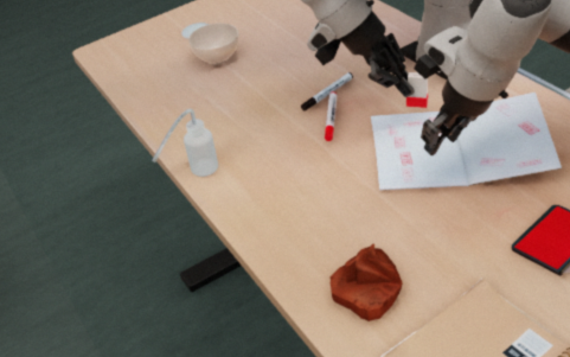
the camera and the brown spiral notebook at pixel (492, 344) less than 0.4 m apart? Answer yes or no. No
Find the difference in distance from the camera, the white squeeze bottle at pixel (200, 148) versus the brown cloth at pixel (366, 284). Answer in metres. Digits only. 0.22
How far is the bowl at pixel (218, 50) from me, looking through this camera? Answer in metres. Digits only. 1.57
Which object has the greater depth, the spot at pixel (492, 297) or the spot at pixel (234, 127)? spot at pixel (234, 127)
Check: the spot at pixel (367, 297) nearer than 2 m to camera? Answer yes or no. Yes
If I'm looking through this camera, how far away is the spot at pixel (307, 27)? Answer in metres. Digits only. 1.71
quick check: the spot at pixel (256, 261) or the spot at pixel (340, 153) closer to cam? spot at pixel (256, 261)
